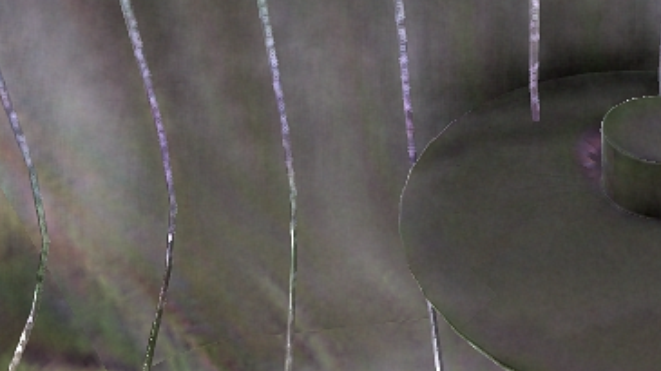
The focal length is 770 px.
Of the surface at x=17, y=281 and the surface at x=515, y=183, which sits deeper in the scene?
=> surface at x=17, y=281
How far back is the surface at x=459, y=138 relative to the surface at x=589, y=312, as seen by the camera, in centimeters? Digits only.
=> 3.4
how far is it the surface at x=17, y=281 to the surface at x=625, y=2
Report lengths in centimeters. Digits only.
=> 12.9
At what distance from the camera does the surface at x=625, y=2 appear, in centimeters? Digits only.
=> 13.7
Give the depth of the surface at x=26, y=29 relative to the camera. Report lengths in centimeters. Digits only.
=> 13.8
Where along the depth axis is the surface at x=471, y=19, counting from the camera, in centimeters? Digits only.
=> 13.9
